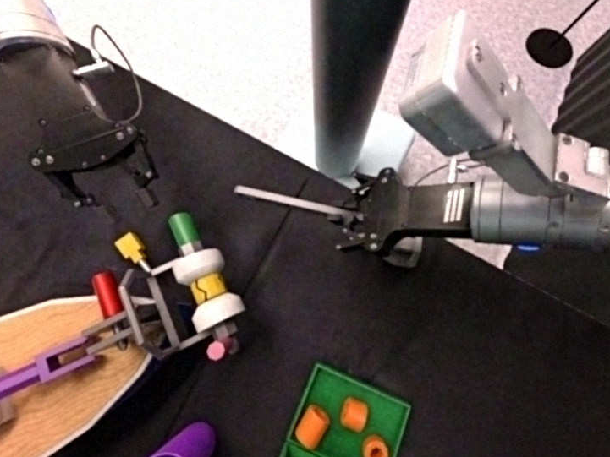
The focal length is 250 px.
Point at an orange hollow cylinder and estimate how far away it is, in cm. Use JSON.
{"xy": [308, 427], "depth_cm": 30.6}
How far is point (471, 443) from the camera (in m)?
0.342
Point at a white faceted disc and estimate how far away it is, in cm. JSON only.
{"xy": [200, 263], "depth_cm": 25.5}
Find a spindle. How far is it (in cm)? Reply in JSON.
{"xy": [180, 225], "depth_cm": 27.4}
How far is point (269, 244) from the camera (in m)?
0.384
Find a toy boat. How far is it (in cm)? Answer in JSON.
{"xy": [52, 346], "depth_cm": 26.3}
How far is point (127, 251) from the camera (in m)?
0.358
